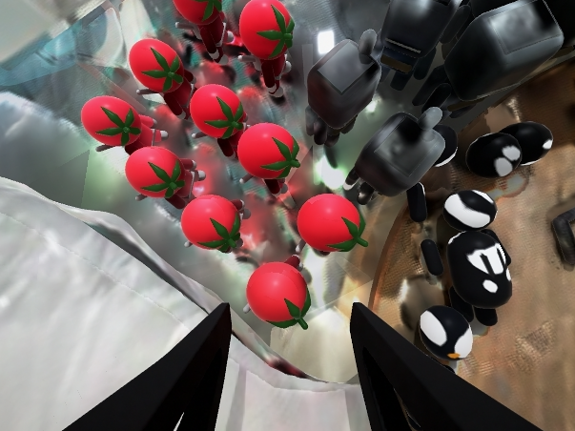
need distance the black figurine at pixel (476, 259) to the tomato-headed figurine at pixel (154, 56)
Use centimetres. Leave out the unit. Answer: 17.6
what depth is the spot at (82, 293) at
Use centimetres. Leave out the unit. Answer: 12.6
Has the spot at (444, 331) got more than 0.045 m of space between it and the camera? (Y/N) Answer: Y
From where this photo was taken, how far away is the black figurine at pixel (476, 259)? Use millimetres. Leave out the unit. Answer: 100
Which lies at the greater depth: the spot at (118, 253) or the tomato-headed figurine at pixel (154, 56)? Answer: spot at (118, 253)
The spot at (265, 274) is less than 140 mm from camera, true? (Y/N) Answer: Y
